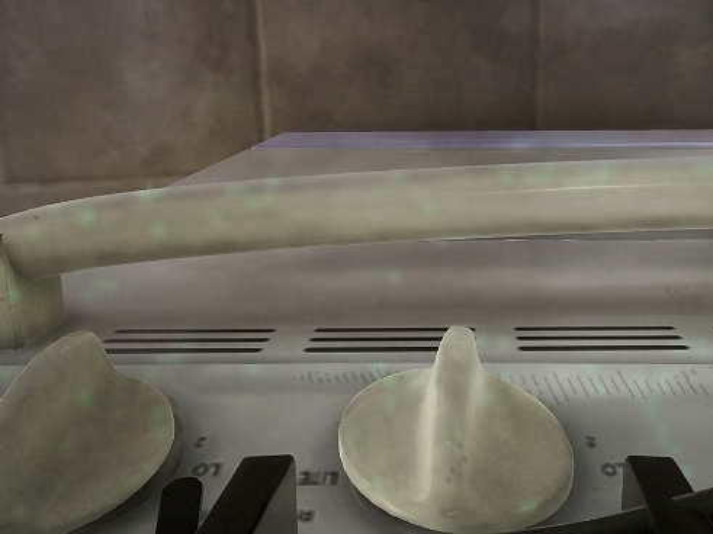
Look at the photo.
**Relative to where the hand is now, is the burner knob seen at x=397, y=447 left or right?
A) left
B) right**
A

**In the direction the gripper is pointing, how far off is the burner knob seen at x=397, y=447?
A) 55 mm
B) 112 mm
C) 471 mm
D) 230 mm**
A

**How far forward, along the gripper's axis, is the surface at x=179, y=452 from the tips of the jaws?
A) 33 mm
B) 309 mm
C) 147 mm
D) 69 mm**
D

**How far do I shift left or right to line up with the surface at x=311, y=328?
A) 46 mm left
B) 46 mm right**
A

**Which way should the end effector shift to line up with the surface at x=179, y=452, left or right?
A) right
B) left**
B

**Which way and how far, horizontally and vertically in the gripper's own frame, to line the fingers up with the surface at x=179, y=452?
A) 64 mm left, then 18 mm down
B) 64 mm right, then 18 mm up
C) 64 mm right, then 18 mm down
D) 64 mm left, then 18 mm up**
A

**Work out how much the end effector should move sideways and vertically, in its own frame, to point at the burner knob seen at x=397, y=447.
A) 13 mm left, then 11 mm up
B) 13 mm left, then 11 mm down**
B

